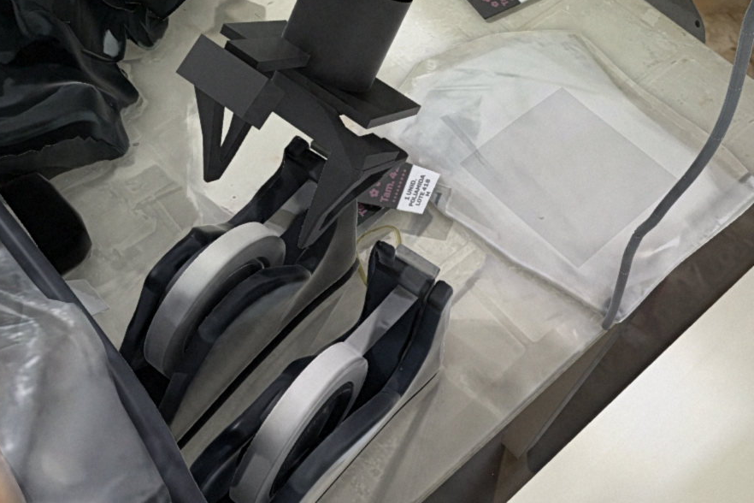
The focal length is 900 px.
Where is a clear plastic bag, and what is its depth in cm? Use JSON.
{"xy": [542, 144], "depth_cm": 70.0}
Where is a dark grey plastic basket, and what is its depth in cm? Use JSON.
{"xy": [35, 266], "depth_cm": 45.8}
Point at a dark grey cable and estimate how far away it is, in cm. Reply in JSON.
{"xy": [725, 115], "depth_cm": 44.2}
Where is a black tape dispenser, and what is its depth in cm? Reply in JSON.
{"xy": [276, 446], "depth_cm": 44.6}
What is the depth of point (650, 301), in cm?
152.1
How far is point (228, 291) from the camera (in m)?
0.536
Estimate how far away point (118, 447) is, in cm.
39.7
